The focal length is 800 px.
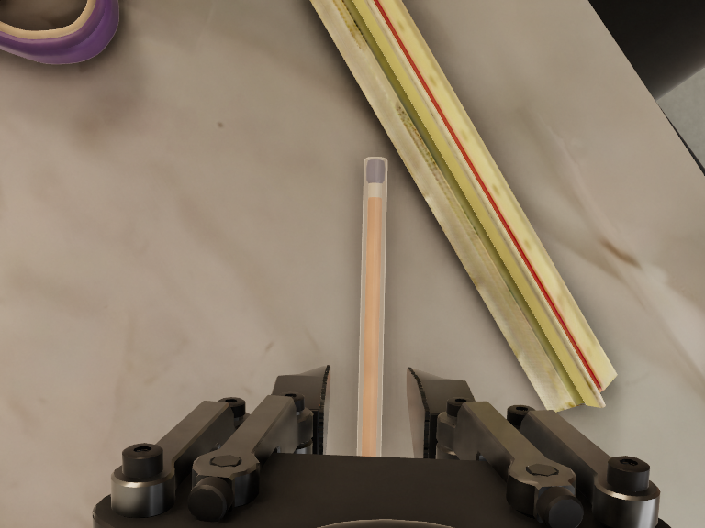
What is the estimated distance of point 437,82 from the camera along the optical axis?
0.836 ft

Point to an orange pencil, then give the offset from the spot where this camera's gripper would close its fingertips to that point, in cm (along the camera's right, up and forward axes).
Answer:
(364, 439), offset (-0.1, -2.1, 1.0)

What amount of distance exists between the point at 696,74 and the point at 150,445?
2.440 feet

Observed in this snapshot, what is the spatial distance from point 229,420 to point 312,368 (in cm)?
10.2

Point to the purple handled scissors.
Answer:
[86, 39]

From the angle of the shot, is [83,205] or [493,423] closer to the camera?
[493,423]

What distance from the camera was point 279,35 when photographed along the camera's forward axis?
27.0 centimetres

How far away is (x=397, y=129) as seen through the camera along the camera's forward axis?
25.6cm

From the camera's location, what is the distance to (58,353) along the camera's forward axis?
10.34 inches

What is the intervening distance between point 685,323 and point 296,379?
138mm

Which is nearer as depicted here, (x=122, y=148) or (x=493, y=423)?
(x=493, y=423)

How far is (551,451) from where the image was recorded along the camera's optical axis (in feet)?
0.488

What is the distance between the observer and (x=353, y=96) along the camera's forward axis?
26.8 cm

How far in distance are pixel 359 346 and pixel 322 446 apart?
0.081m

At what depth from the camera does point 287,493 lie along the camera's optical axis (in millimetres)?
134

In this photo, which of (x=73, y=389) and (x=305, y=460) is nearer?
(x=305, y=460)

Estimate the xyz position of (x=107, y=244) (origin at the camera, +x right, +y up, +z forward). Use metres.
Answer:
(-0.081, 0.007, 0.265)

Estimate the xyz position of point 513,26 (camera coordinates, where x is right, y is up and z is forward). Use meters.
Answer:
(0.054, 0.081, 0.270)

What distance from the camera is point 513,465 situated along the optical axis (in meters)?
0.133

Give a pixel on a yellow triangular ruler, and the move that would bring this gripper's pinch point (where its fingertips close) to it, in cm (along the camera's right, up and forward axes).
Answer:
(537, 296), offset (5.0, 2.5, -0.5)
